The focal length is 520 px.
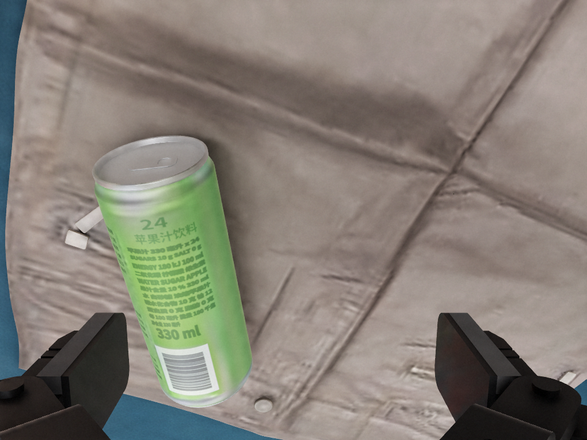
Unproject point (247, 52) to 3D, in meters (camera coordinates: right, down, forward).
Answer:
(-0.022, -0.080, 0.250)

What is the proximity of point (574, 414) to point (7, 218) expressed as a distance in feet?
0.961

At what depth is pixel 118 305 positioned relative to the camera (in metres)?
0.328

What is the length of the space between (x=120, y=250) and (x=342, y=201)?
121 mm

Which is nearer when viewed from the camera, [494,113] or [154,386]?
[494,113]

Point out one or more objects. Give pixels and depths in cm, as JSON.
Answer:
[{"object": "green drink can", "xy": [194, 369], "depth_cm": 28.0}]

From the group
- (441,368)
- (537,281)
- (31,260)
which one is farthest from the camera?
(537,281)

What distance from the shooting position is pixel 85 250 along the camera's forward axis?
12.04 inches

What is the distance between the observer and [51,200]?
0.945ft

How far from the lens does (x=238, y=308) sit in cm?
28.7

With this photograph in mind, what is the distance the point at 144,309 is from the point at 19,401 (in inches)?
6.69

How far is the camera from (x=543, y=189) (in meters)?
0.294

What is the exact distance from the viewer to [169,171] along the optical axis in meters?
0.239

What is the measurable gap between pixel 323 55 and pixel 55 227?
0.579 feet

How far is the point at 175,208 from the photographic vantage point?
0.231m

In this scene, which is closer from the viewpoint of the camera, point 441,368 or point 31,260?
point 441,368

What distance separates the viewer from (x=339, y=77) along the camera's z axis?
0.258 metres

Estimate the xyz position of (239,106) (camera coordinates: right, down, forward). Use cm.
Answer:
(-2.6, -5.6, 25.8)
